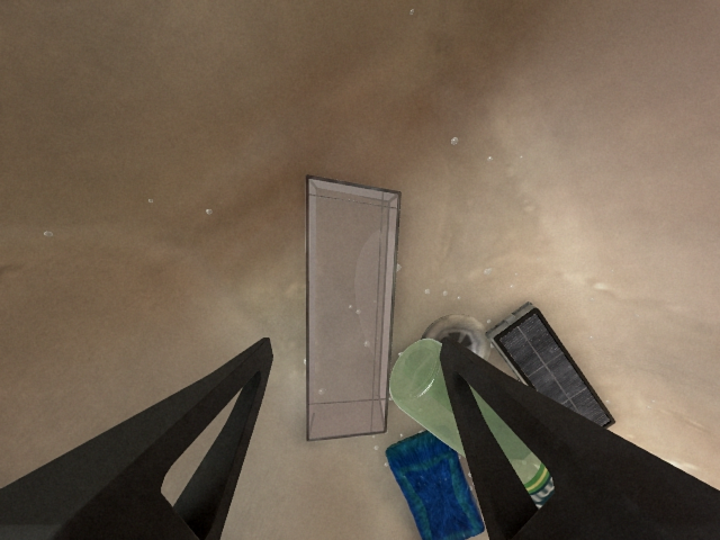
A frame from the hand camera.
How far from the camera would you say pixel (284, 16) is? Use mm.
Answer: 96mm
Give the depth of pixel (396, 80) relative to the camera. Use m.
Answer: 0.160m
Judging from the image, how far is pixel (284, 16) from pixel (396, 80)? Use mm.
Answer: 91mm
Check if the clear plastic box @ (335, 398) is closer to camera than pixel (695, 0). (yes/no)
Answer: No
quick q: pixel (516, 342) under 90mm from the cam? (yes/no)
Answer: No
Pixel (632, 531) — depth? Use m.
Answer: 0.037m
